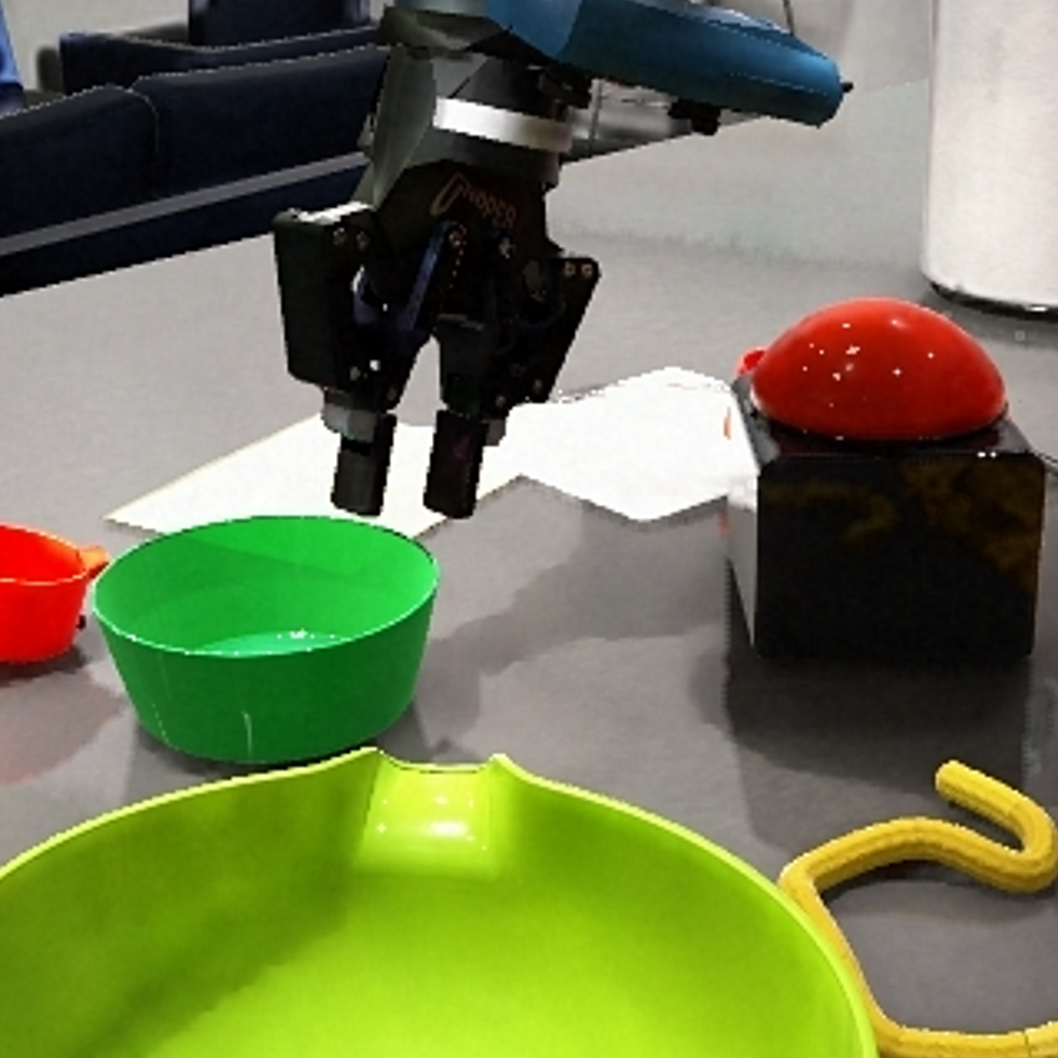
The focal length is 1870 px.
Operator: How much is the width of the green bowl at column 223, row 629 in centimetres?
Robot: The span of the green bowl at column 223, row 629 from edge to edge is 10.6 cm.
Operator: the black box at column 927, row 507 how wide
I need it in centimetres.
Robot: The width of the black box at column 927, row 507 is 11.9 cm.
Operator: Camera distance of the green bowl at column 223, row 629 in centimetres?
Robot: In this image, the depth of the green bowl at column 223, row 629 is roughly 70.0 cm.
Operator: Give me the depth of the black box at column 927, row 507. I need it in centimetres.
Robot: The black box at column 927, row 507 lies at roughly 64.1 cm from the camera.
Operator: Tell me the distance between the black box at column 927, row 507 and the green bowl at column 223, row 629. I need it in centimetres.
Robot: The vector from the black box at column 927, row 507 to the green bowl at column 223, row 629 has a length of 25.6 cm.
